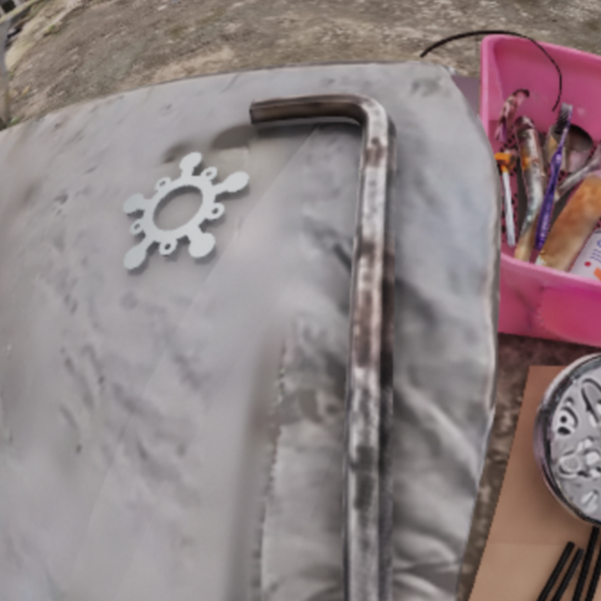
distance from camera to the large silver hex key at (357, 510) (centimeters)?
9.0 centimeters

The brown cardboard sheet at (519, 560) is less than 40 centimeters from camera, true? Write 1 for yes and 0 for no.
1

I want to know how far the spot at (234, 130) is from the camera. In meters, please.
0.179 meters

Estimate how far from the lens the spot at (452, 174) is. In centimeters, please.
14.3 centimeters

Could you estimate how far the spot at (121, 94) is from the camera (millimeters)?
225 millimeters

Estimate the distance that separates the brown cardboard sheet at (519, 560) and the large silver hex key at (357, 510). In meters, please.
0.278 meters

